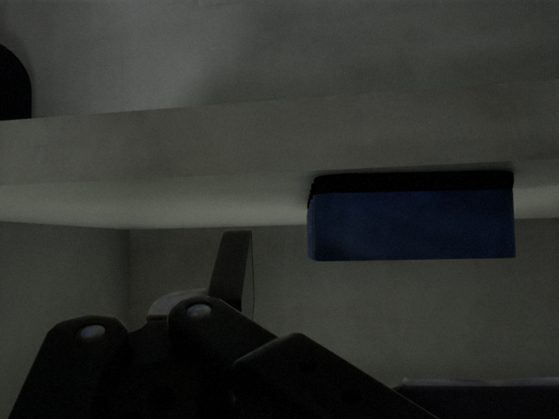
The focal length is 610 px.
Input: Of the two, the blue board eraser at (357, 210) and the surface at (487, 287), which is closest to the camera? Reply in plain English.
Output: The nearer to the camera, of the blue board eraser at (357, 210) and the surface at (487, 287), is the blue board eraser at (357, 210).
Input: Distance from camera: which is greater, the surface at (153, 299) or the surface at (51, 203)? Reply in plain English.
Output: Checking the surface at (153, 299) against the surface at (51, 203), the farther from the camera turns out to be the surface at (153, 299).
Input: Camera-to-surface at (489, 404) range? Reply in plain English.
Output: The surface at (489, 404) lies at roughly 9.1 centimetres from the camera.
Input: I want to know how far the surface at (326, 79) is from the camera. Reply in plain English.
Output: The distance from the camera to the surface at (326, 79) is 46.0 centimetres.
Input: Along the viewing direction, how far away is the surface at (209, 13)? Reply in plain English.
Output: The picture puts the surface at (209, 13) at a depth of 48.4 centimetres.
